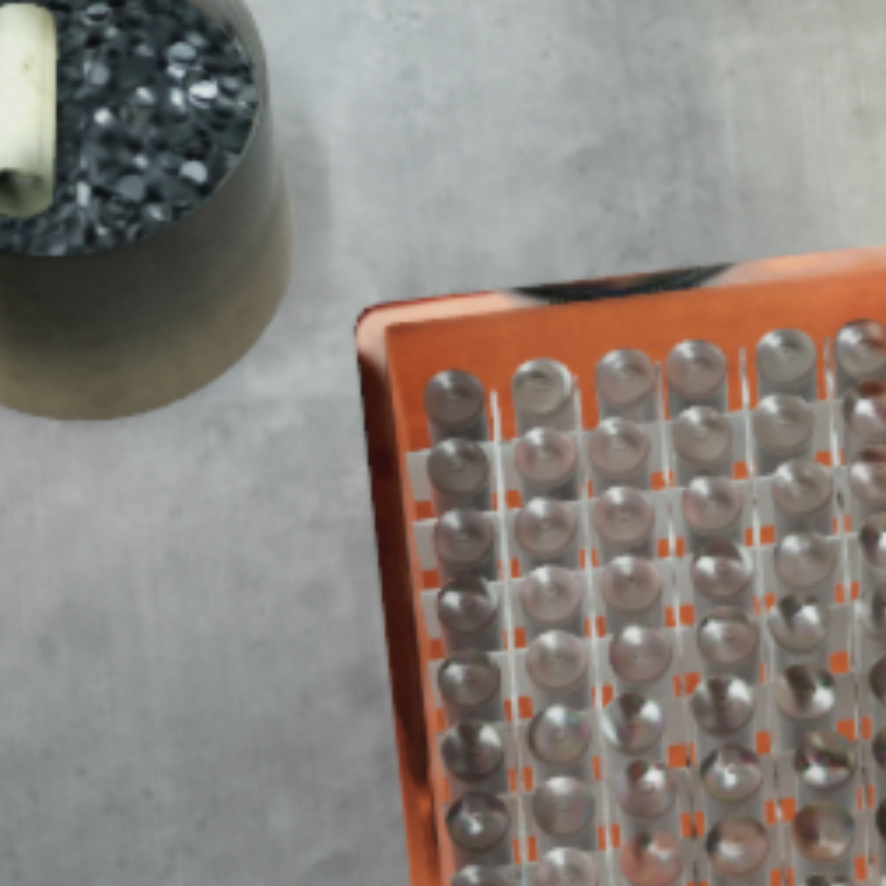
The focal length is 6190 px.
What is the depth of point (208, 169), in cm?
334.8
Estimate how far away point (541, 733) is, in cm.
323.8
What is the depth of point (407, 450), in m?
3.391
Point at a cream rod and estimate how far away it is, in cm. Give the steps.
Location: (29, 89)
Opposite edges: (19, 3), (19, 217)
Span in pixels = 217 − 3 = 214 px
True span ≈ 11.9 cm
Depth = focal length × true span / span in pixels = 6190 × 11.9 / 214 = 344.2 cm
